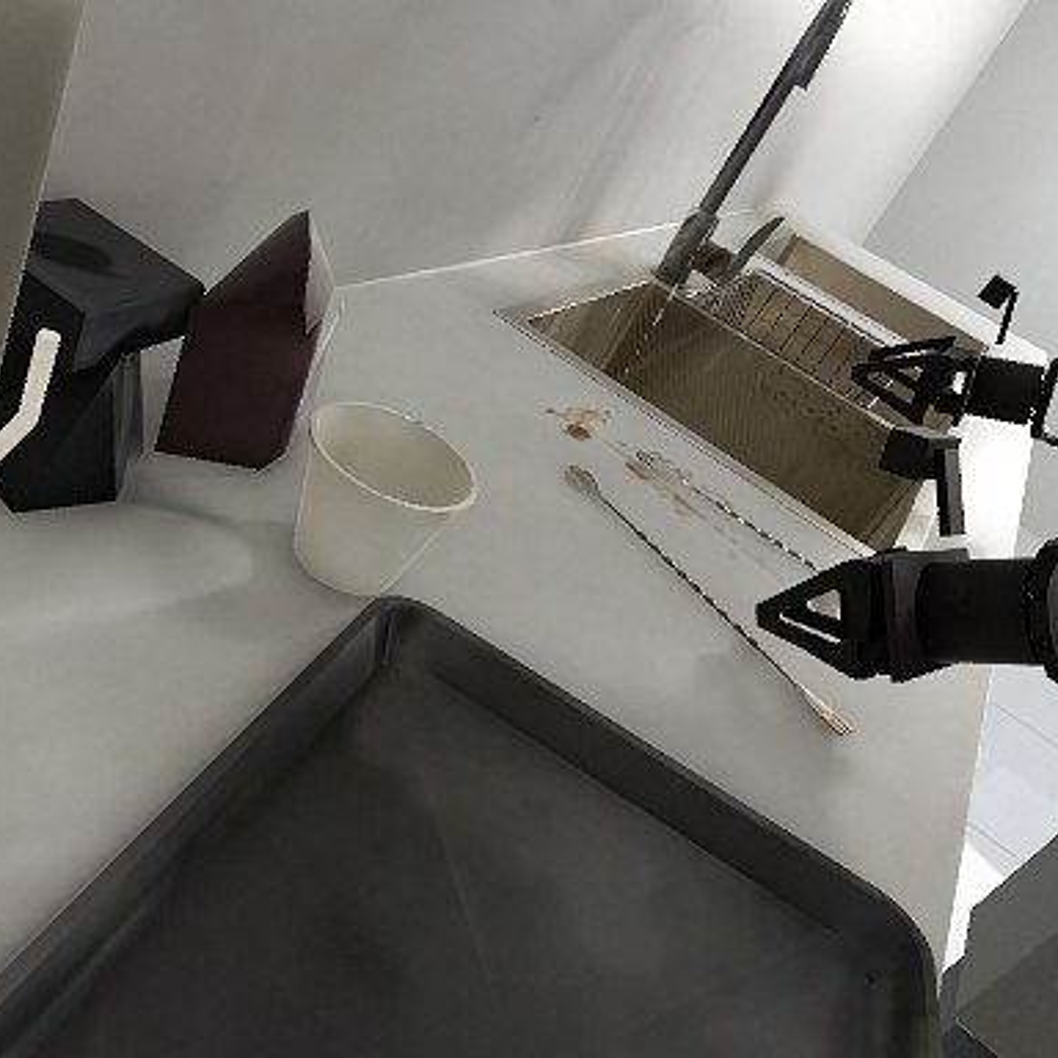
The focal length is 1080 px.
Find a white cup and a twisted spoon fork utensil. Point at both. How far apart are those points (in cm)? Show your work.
White cup: pixel (367, 505), depth ≈ 52.1 cm
Twisted spoon fork utensil: pixel (841, 728), depth ≈ 65.1 cm
Difference in the image plane ≈ 31.4 cm
Depth difference = 65.1 − 52.1 = 13.0 cm
Distance = √(difference in the image plane² + depth difference²) = √(31.4² + 13.0²) = 34.0 cm
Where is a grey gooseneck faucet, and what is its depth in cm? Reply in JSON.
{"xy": [816, 48], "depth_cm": 104.0}
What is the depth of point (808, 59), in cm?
104.2
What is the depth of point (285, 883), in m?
0.401
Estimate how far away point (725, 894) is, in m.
0.493
